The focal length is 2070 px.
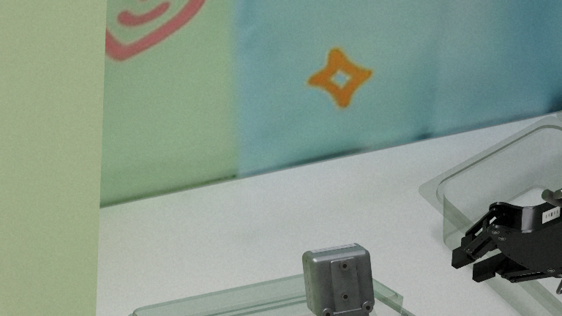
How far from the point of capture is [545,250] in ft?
5.431

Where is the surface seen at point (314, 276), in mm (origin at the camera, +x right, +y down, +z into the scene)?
(23, 80, 1400)

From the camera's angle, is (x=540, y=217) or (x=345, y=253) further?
(x=540, y=217)

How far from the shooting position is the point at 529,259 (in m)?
1.669

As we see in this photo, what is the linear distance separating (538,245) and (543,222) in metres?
0.026

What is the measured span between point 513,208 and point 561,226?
0.046 metres

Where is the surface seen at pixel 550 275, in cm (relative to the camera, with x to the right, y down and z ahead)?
(22.0, 9.6, 168.6)

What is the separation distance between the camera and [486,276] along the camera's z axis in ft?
5.607

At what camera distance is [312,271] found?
4.595 feet

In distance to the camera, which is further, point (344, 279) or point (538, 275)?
point (538, 275)

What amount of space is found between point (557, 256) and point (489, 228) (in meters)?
0.065

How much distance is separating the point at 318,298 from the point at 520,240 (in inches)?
11.66

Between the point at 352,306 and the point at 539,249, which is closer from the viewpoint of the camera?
the point at 352,306

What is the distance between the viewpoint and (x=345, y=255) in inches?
55.25

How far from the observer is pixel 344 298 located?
1.403 metres

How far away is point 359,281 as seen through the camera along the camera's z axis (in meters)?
1.408

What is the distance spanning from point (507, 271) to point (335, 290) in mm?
329

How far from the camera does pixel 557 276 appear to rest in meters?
1.686

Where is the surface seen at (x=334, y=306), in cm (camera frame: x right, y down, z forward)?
(3.6, 10.1, 140.4)

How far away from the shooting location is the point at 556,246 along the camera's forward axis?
5.408 ft

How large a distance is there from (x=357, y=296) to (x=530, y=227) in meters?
0.276
